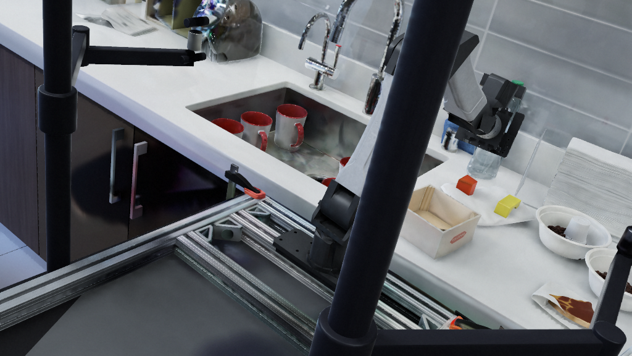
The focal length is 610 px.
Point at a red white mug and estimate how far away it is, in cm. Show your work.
Pixel: (287, 134)
Opposite edges: (286, 148), (293, 104)
Size in the image = √((293 − 286)² + (148 − 104)²) = 45 px
Real size ≈ 13.5 cm
Depth = focal length × real size ÷ size in the image = 610 × 13.5 ÷ 45 = 183.0 cm
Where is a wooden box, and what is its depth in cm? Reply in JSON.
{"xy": [441, 229], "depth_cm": 112.7}
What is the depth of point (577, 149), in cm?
134.3
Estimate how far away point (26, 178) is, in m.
1.971
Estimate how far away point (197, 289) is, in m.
1.002
